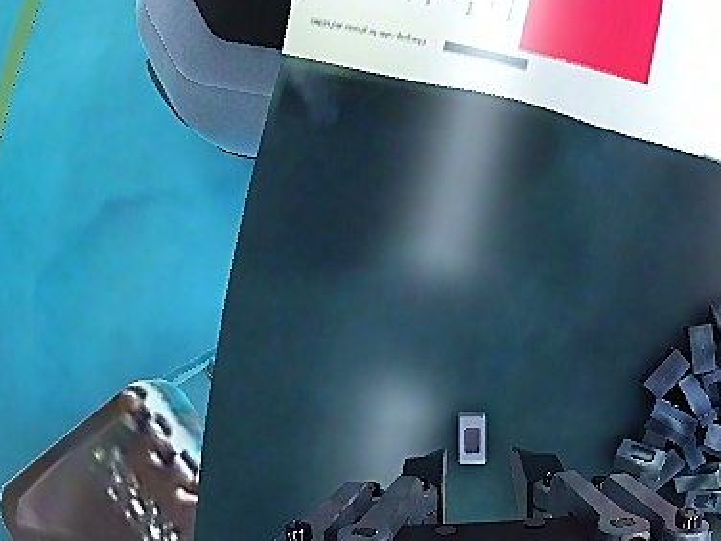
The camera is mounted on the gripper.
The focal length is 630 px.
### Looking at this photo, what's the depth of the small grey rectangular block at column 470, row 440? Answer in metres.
0.244 m

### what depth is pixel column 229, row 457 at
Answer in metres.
0.262 m

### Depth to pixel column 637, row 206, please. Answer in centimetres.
23.5 cm

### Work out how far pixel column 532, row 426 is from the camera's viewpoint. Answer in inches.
9.6 in

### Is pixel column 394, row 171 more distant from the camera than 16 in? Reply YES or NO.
NO

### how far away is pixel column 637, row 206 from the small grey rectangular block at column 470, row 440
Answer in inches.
4.6 in

